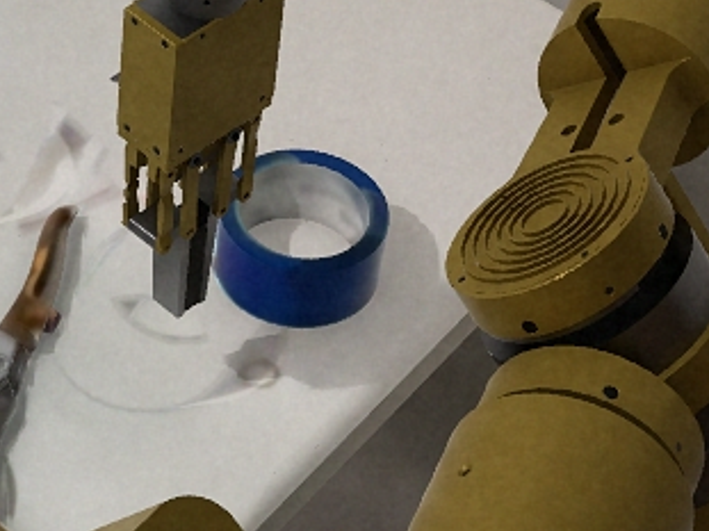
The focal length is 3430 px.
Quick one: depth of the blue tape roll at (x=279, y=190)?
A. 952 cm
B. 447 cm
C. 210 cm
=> C.
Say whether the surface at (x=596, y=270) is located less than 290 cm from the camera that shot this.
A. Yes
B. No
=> A.
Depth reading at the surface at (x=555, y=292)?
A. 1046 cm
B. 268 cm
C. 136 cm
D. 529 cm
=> C.
